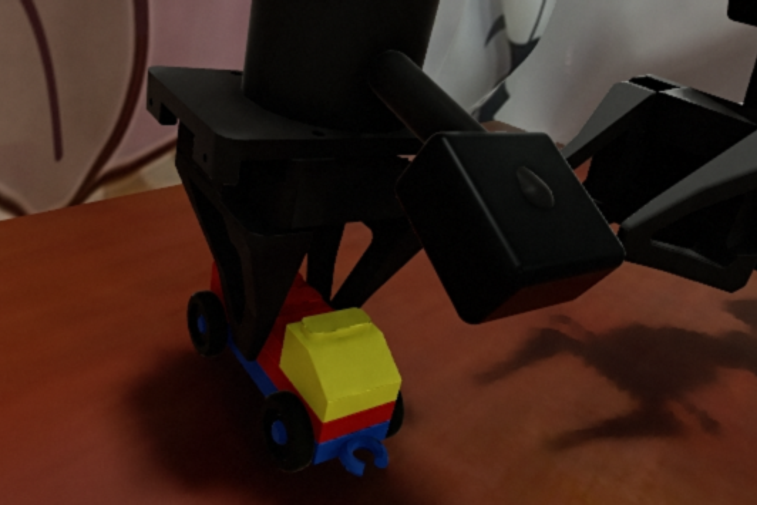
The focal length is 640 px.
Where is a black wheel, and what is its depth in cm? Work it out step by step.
Location: (300, 448)
Edge pixels: (277, 391), (297, 470)
Apparent size = √((297 - 277)² + (470 - 391)²) = 81 px
Real size ≈ 2.7 cm
Distance = focal length · real size / apparent size = 640 · 2.7 / 81 = 21.3 cm
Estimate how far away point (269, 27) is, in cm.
18.4
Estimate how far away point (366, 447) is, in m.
0.226
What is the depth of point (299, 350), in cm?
21.9
